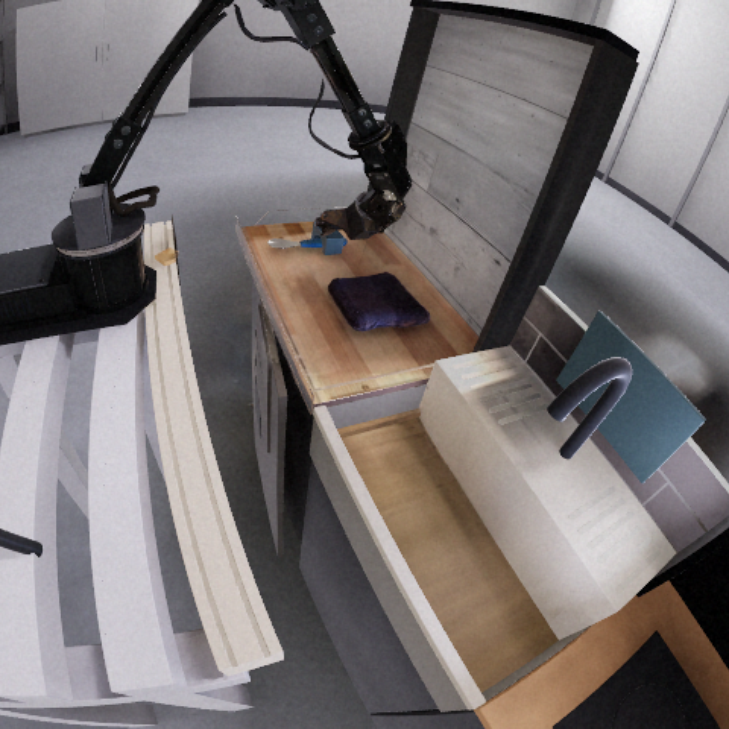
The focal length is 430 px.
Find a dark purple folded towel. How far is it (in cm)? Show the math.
Location: (372, 306)
Endpoints: (335, 304), (414, 298)
Size in pixels = sqrt((414 - 335)**2 + (304 - 298)**2) = 79 px
True size ~ 10.6 cm
Depth = focal length * true size / size in pixels = 430 * 10.6 / 79 = 57.7 cm
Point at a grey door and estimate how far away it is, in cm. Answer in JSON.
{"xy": [271, 398], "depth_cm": 51.2}
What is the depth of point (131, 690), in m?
0.160
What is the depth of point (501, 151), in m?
0.464
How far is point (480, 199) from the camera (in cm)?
51.6
